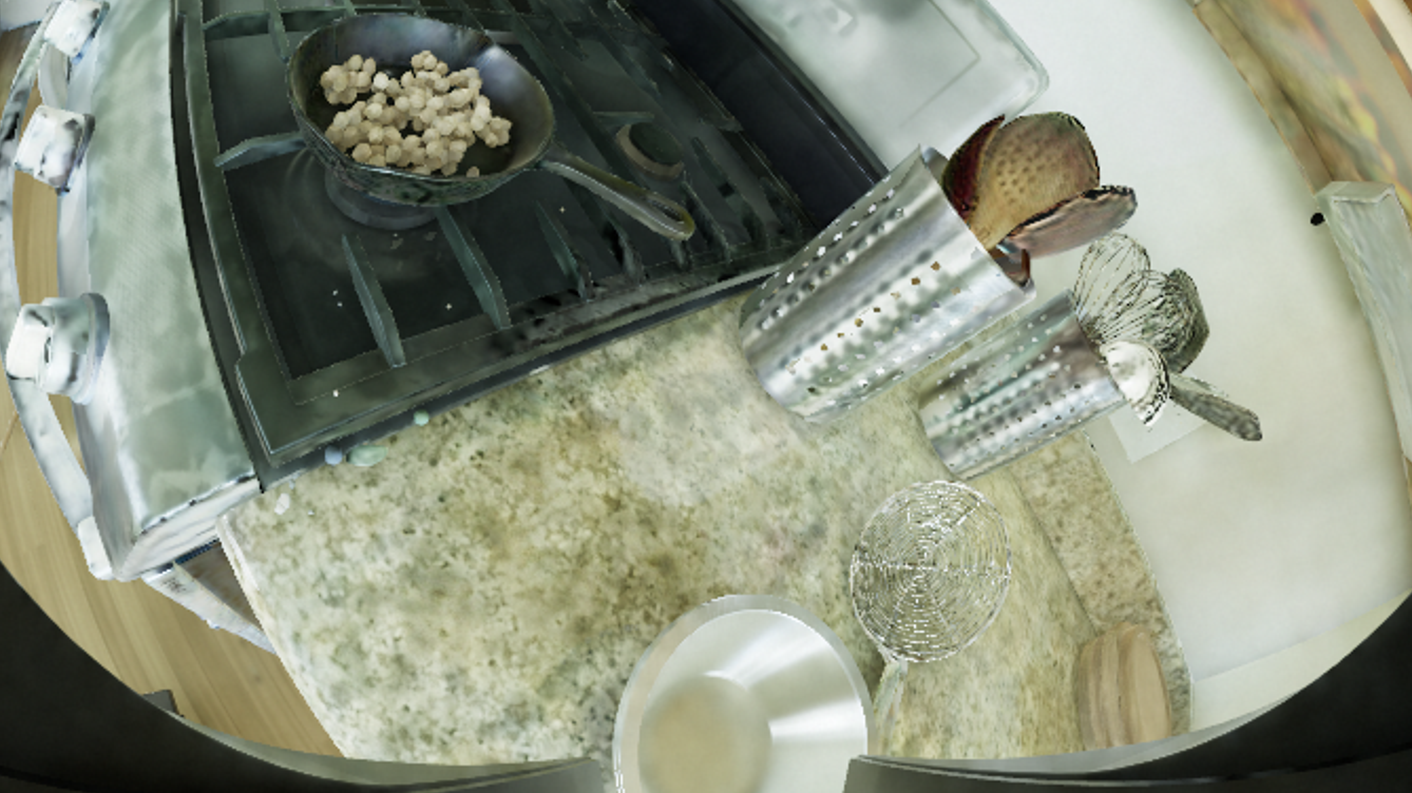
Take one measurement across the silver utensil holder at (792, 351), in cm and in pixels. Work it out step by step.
Actual size: about 11.0 cm
Opposite edges: (824, 230), (923, 368)
Size in the image = sqrt((923 - 824)^2 + (368 - 230)^2) = 170 px
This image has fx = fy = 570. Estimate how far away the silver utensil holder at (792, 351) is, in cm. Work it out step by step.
Distance from the camera = focal length * actual size / size in the image = 570 * 11.0 / 170 = 36.9 cm
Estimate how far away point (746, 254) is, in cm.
42.9
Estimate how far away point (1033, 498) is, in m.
0.597
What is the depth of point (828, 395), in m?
0.376
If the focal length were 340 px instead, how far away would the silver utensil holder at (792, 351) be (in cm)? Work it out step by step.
Distance from the camera = focal length * actual size / size in the image = 340 * 11.0 / 170 = 22.0 cm
